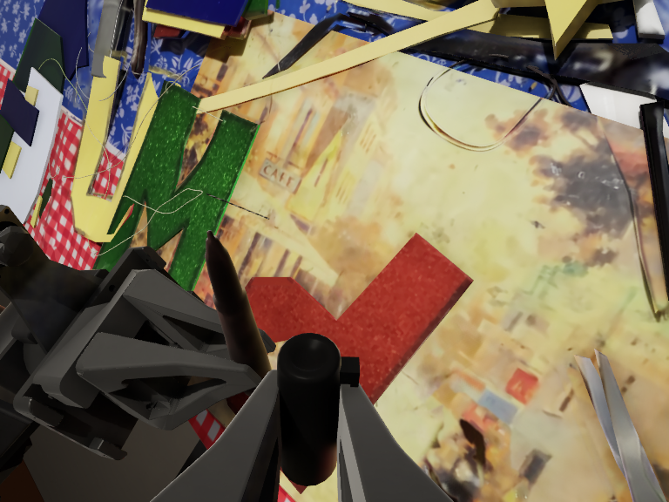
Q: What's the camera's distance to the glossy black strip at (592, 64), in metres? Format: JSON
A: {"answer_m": 0.249}
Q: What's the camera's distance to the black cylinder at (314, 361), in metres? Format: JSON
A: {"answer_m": 0.092}
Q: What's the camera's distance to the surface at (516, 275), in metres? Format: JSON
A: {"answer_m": 0.262}
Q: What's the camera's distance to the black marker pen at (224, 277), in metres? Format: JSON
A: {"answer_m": 0.157}
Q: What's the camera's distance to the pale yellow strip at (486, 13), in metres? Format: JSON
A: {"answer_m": 0.278}
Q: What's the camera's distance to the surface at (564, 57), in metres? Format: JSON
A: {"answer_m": 0.257}
